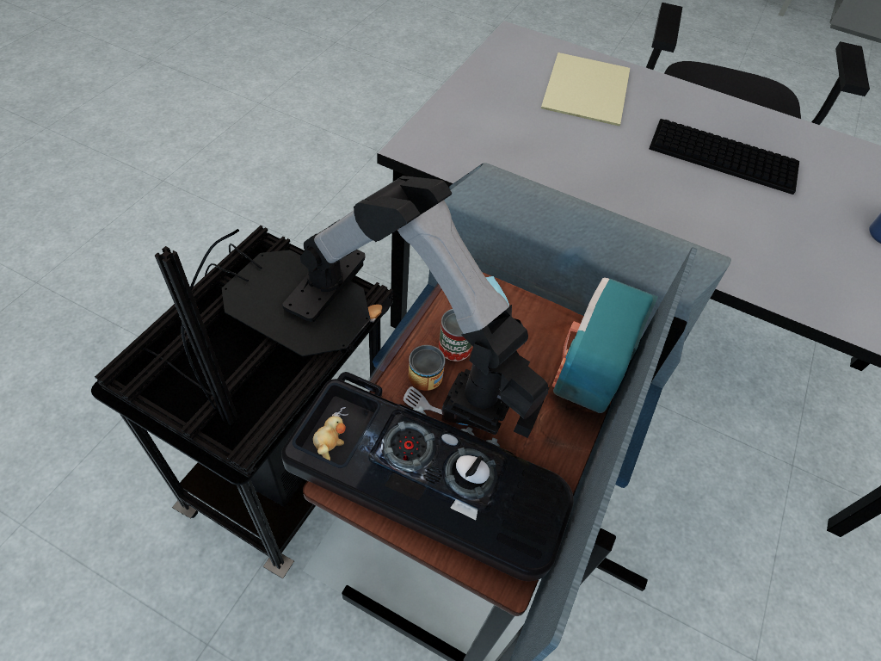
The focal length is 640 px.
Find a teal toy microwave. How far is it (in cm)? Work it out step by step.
Pixel: (616, 311)
Opposite edges: (576, 403), (626, 284)
Size in the image = √((626 - 576)² + (403 - 284)²) = 129 px
Actual size ≈ 23.7 cm
Distance = focal length × actual size / size in the image = 640 × 23.7 / 129 = 117.6 cm
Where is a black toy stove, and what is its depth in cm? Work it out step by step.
Pixel: (516, 540)
Opposite edges: (304, 414), (563, 535)
Size in the image = √((563 - 304)² + (535 - 414)²) = 286 px
Actual size ≈ 46.7 cm
Distance = focal length × actual size / size in the image = 640 × 46.7 / 286 = 104.5 cm
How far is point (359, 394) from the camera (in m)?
1.11
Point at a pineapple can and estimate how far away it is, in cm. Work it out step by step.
Pixel: (430, 367)
Opposite edges: (427, 345), (427, 390)
Size in the image = 390 - 345 = 45 px
Actual size ≈ 8.3 cm
Distance = focal length × actual size / size in the image = 640 × 8.3 / 45 = 118.0 cm
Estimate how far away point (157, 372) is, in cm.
117.0
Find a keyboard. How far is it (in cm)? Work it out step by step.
Pixel: (744, 162)
Opposite edges: (654, 133), (797, 177)
Size in the image = √((797 - 654)² + (177 - 133)²) = 150 px
Actual size ≈ 35.6 cm
Distance = focal length × actual size / size in the image = 640 × 35.6 / 150 = 151.9 cm
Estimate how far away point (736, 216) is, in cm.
148.4
